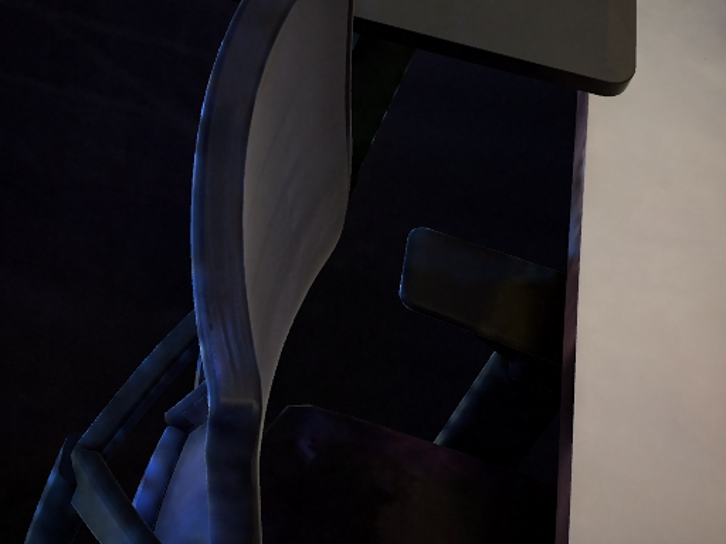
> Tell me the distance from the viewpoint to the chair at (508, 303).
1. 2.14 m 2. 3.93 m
1
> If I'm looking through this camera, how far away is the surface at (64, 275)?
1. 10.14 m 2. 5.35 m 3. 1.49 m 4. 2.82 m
4
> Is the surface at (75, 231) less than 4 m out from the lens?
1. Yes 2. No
1
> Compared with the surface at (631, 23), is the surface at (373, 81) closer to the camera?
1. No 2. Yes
1
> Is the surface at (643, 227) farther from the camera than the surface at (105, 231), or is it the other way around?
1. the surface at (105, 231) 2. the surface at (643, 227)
1
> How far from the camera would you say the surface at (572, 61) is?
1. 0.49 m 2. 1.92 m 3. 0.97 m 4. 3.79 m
2
